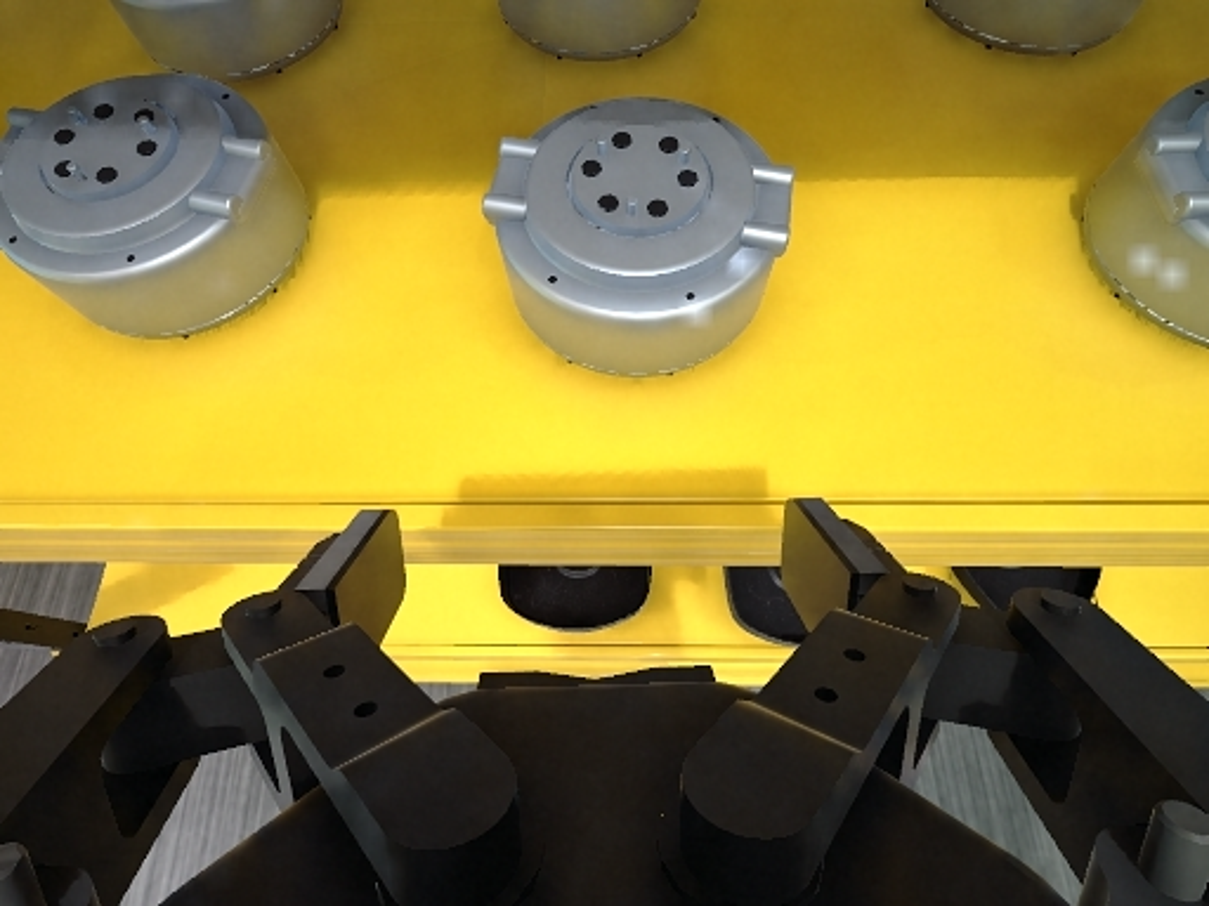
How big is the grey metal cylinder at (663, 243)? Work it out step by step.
Physical span ≈ 9.4 cm
Edge pixels: (489, 188), (769, 277)
Span in the image = √((769 - 489)² + (277 - 188)²) = 294 px
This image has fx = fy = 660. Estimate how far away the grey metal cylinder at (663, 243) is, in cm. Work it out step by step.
Depth = focal length · physical span / span in the image = 660 · 9.4 / 294 = 21.1 cm
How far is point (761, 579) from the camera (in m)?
0.601
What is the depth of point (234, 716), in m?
0.097
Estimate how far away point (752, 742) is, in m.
0.062
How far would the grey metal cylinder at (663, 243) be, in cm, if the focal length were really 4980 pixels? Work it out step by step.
Depth = focal length · physical span / span in the image = 4980 · 9.4 / 294 = 159.2 cm
